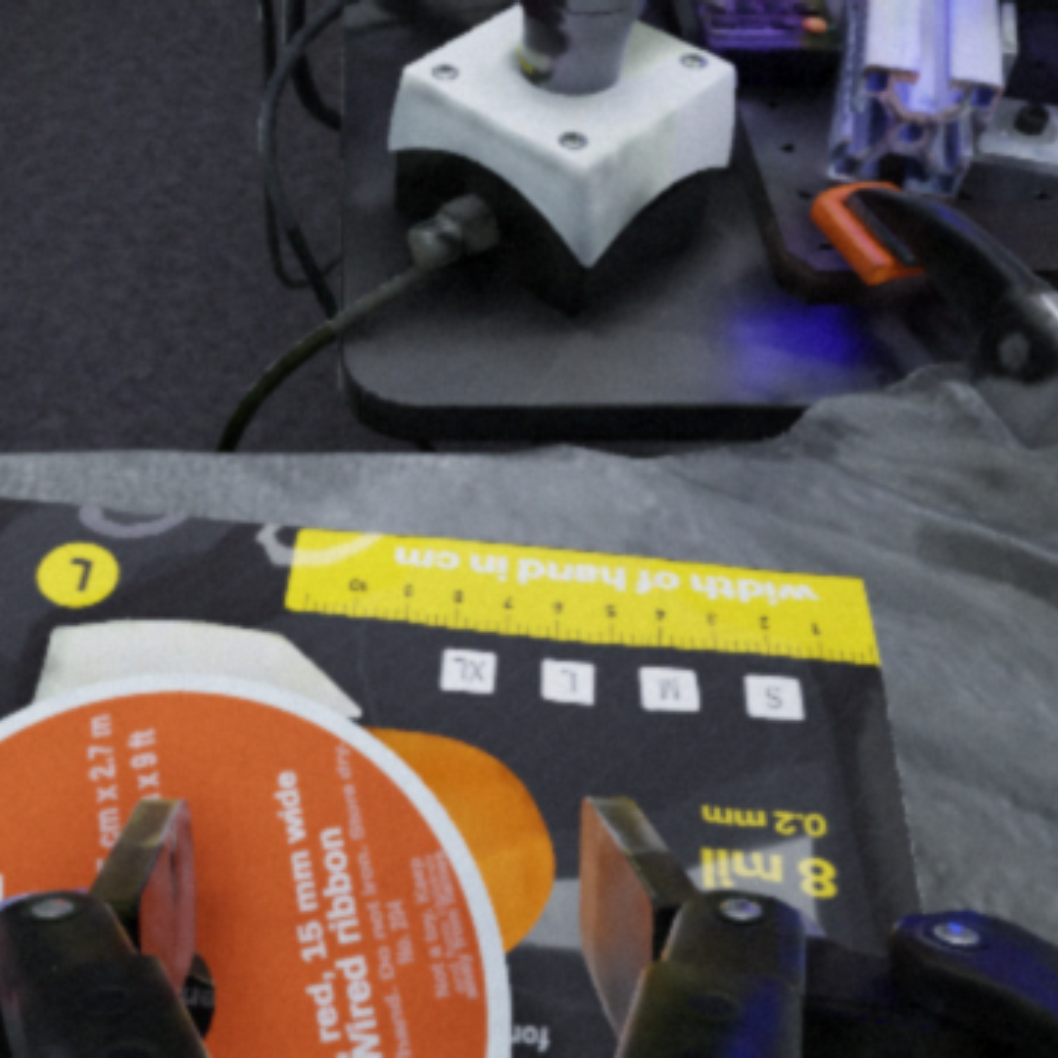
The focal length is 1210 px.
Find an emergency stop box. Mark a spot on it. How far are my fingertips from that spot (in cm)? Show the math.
Where the fingertips would meet: pixel (385, 860), depth ≈ 16.7 cm
Emergency stop box: pixel (518, 130), depth ≈ 34.0 cm
Ahead = object depth - fingertip depth = 34.0 - 16.7 = 17.3 cm
Right of the fingertips ≈ 4.2 cm
Down from the fingertips ≈ -15.8 cm
Total distance = √(ahead² + right² + down²) = √(17.3² + 4.2² + (-15.8)²) = 23.8 cm
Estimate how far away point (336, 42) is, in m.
1.804
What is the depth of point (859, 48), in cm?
38.2
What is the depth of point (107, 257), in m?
1.501
